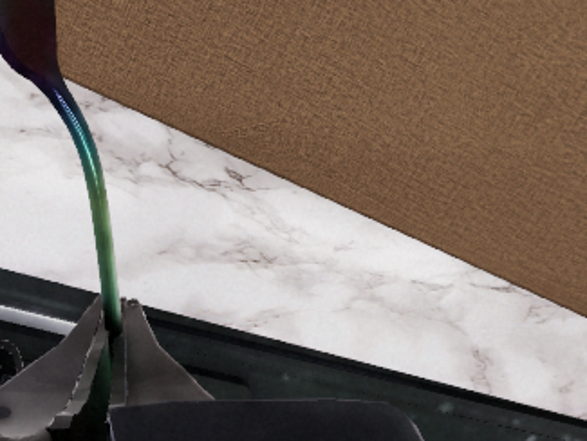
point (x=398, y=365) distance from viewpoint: 0.423 m.
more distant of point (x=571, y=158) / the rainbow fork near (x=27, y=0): Point (x=571, y=158).
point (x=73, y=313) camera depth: 0.350 m.
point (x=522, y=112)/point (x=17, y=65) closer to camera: Point (x=17, y=65).
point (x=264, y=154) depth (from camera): 0.342 m.
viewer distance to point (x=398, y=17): 0.341 m.
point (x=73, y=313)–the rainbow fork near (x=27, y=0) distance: 0.310 m.
